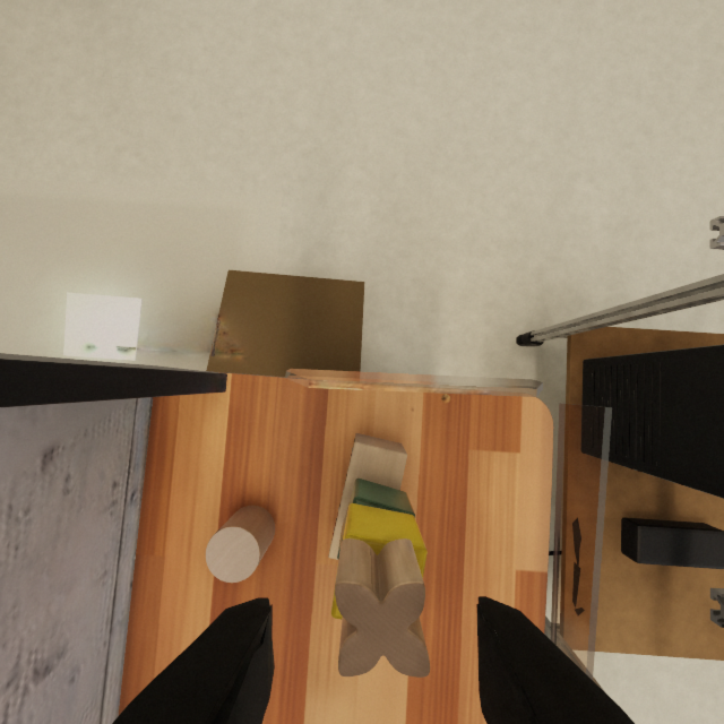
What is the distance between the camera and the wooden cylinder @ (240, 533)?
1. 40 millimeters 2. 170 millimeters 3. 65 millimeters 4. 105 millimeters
2
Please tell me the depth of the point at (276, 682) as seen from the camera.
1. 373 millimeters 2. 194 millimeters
2
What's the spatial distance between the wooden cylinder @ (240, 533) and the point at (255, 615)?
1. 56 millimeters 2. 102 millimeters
2
